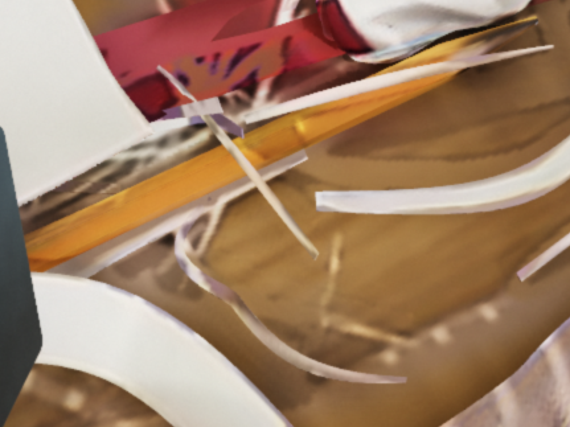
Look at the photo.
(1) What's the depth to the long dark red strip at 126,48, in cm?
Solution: 18.7 cm.
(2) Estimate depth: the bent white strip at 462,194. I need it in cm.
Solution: 17.8 cm.
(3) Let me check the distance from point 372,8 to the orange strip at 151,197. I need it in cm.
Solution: 5.6 cm.
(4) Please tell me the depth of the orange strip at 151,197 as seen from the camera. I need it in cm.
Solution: 17.2 cm.
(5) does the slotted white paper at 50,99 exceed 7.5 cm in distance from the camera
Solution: Yes.
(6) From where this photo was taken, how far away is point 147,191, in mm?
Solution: 172 mm.
